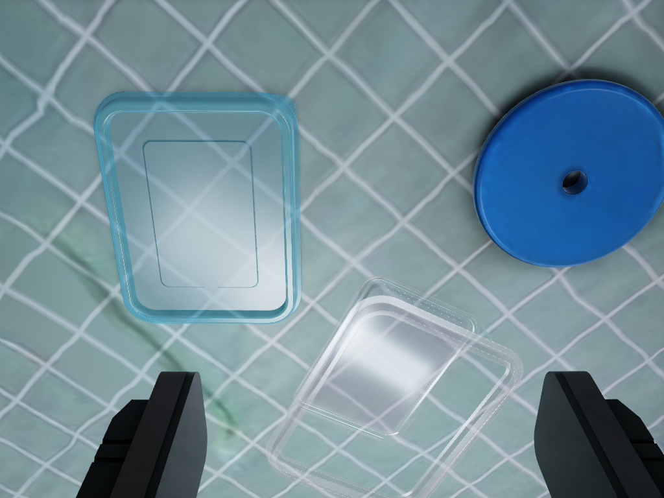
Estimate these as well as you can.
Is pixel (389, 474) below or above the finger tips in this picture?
below

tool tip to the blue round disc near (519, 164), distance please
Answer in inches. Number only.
9.6

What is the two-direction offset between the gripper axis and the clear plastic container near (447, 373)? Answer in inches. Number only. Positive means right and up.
2.7, -6.9

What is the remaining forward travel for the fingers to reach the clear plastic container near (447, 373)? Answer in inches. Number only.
9.3

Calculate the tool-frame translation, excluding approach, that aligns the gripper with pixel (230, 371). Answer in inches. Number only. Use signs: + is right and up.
-3.0, -7.0

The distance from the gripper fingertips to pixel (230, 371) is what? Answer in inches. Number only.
12.1

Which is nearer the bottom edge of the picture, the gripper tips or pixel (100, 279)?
the gripper tips

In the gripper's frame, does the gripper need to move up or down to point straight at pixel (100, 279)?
down

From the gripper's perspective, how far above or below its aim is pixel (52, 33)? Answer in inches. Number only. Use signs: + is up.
1.5

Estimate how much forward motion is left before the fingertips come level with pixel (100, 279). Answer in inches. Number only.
9.4

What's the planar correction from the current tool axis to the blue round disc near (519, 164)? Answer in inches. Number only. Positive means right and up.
3.6, -1.1

